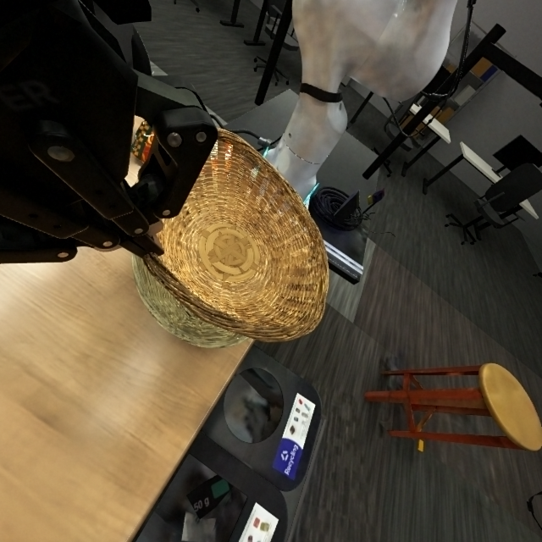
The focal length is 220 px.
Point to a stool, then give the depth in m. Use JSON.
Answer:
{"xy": [506, 392], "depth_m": 0.974}

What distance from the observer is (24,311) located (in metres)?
0.200

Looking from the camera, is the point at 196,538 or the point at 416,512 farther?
the point at 416,512

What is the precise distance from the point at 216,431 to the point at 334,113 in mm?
794

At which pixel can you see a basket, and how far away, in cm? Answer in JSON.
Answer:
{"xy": [225, 243], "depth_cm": 24.5}

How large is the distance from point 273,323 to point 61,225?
13.7cm

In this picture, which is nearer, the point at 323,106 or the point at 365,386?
the point at 323,106

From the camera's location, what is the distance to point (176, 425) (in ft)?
0.680

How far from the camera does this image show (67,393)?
7.35 inches

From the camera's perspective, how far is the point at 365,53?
0.317 metres

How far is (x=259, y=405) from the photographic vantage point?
919 millimetres

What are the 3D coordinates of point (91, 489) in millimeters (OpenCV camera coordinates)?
(-140, 170, 169)

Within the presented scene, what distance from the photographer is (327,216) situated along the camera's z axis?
62.1 cm

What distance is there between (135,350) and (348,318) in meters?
1.697

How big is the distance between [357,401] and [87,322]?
63.68 inches

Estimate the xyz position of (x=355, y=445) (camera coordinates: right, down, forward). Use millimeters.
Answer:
(494, 1024, 1267)

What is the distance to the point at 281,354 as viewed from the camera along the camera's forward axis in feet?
4.405

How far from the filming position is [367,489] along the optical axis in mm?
1182
